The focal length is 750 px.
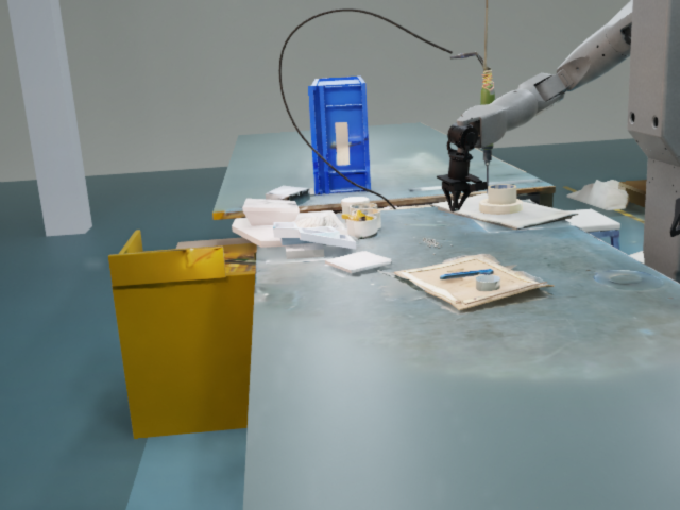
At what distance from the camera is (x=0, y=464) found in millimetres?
2583

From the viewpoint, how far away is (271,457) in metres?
1.037

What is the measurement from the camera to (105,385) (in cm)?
316.3

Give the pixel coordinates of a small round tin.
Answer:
[480,286]

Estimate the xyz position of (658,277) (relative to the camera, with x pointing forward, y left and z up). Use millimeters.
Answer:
(1683, -710, -51)

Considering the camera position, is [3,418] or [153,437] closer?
[153,437]

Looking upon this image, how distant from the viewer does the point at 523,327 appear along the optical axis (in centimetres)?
144.2

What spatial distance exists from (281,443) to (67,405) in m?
2.195

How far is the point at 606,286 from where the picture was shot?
5.403 ft

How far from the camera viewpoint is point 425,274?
1.791 metres

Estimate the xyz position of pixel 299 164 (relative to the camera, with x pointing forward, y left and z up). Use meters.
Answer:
(3.614, 0.196, 0.435)

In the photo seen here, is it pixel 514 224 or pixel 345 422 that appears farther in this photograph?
pixel 514 224

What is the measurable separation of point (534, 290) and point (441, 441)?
0.683 meters

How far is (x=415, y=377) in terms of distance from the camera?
125.5 cm

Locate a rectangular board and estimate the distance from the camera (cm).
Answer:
[517,282], 167.8 cm

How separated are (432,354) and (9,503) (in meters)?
1.678

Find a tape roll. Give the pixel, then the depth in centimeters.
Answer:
(504, 194), 228.1 centimeters

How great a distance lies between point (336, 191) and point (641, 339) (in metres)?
1.628

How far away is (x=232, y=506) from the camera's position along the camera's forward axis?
2.273 metres

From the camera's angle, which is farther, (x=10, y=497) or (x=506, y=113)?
(x=10, y=497)
